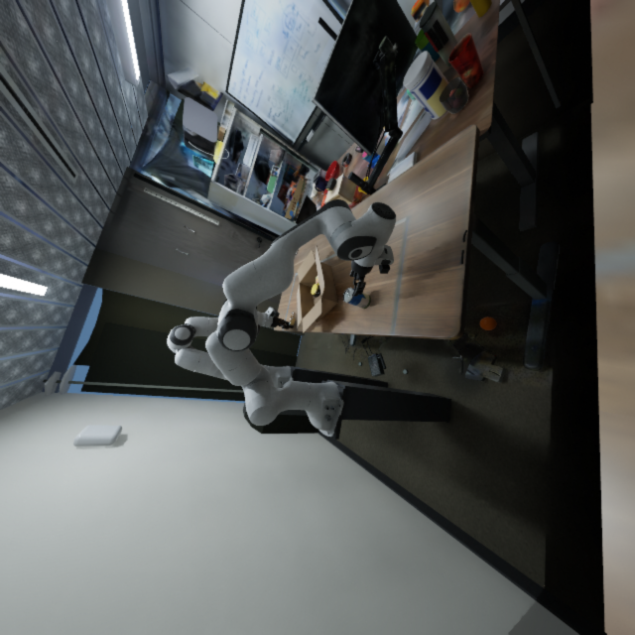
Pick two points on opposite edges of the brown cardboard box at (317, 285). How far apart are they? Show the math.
Actual span ≈ 38.9 cm
Endpoints: (317, 250), (317, 321)
Span in the image = 321 − 250 = 71 px
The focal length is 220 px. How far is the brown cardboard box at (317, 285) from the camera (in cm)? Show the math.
Distance from the camera = focal length × actual span / span in the image = 220 × 38.9 / 71 = 120.5 cm
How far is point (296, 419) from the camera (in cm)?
214.6
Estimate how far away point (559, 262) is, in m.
1.125
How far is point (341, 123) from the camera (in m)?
1.025
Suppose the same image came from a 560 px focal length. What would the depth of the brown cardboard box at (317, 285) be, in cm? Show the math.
Distance from the camera = focal length × actual span / span in the image = 560 × 38.9 / 71 = 306.8 cm
